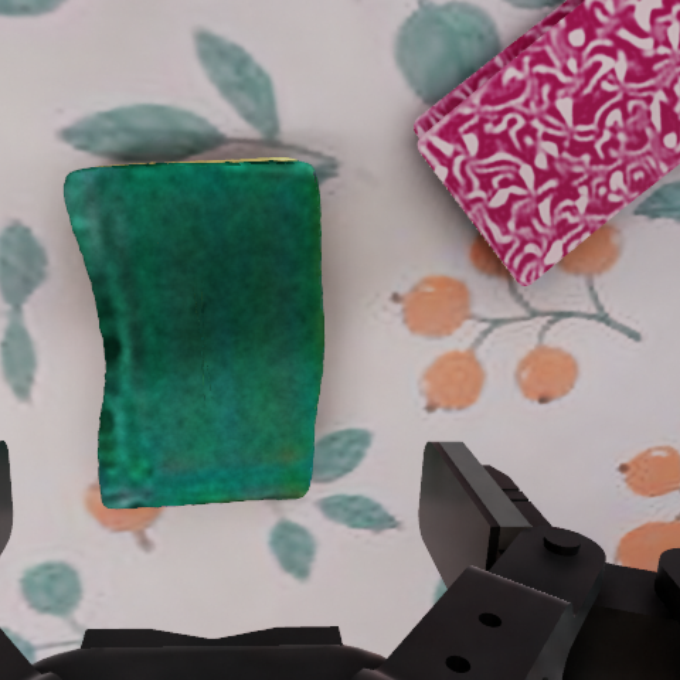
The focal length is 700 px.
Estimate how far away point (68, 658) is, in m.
0.079
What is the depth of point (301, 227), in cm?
18.6
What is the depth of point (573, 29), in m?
0.199
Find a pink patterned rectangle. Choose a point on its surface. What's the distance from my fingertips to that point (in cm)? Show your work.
Where the fingertips would meet: at (219, 470), depth ≈ 15.1 cm
Pink patterned rectangle: at (631, 77), depth ≈ 20.4 cm
Forward = object depth − fingertip depth = 20.4 − 15.1 = 5.3 cm
Right of the fingertips ≈ 11.7 cm
Down from the fingertips ≈ -10.5 cm
Straight-line distance = √(forward² + right² + down²) = √(5.3² + 11.7² + (-10.5)²) = 16.6 cm
